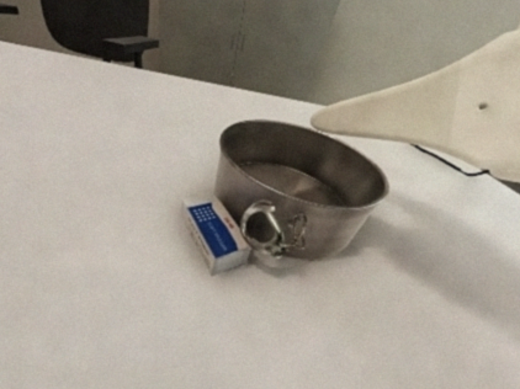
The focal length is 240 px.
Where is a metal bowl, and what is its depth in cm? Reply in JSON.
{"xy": [260, 163], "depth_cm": 15.8}
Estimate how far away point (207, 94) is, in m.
0.28
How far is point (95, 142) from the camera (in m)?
0.15
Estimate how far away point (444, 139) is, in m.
0.07
